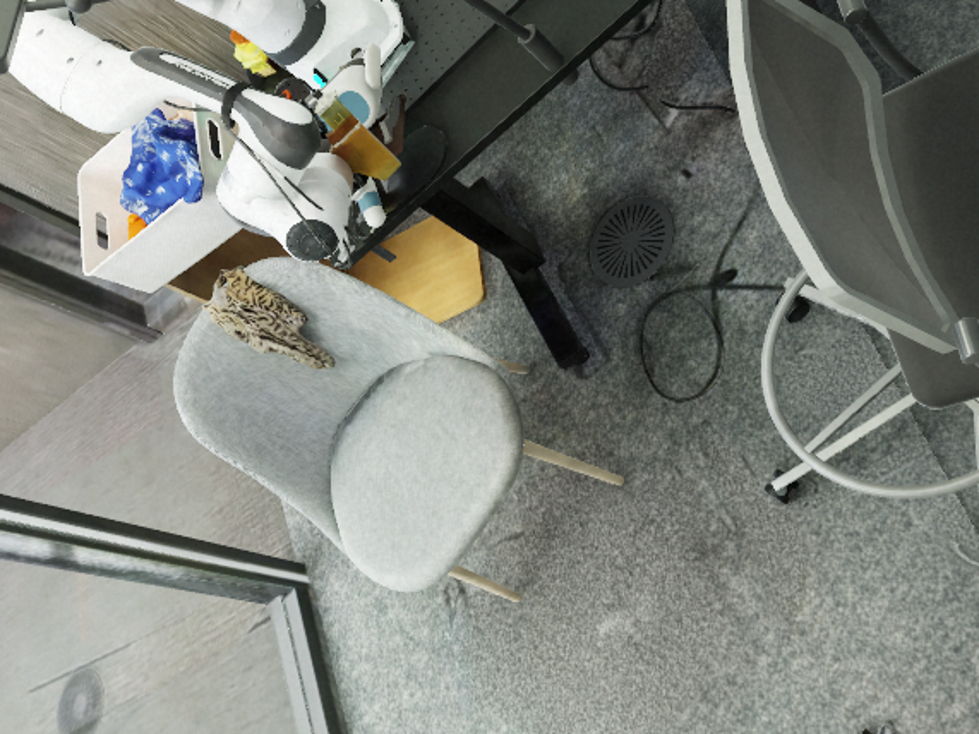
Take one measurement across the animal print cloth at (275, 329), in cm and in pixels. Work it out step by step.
Actual span ≈ 26.4 cm
Opposite edges: (214, 284), (327, 368)
Apparent span = sqrt((327 - 214)^2 + (368 - 284)^2) = 141 px
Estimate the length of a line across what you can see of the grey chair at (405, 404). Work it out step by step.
Actual span ≈ 48.2 cm
Opposite edges: (312, 522), (459, 338)
Apparent span = sqrt((459 - 312)^2 + (522 - 338)^2) = 236 px
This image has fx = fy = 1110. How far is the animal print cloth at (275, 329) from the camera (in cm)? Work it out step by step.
Depth = focal length * actual span / apparent span = 1110 * 26.4 / 141 = 207.8 cm
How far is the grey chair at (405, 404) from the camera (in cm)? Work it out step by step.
Depth = focal length * actual span / apparent span = 1110 * 48.2 / 236 = 226.7 cm
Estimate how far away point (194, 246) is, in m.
2.334
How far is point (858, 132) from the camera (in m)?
1.461
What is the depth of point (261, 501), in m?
3.073
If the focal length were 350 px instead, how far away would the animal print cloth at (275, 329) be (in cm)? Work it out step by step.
Depth = focal length * actual span / apparent span = 350 * 26.4 / 141 = 65.5 cm
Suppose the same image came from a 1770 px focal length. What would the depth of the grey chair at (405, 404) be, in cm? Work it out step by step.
Depth = focal length * actual span / apparent span = 1770 * 48.2 / 236 = 361.5 cm
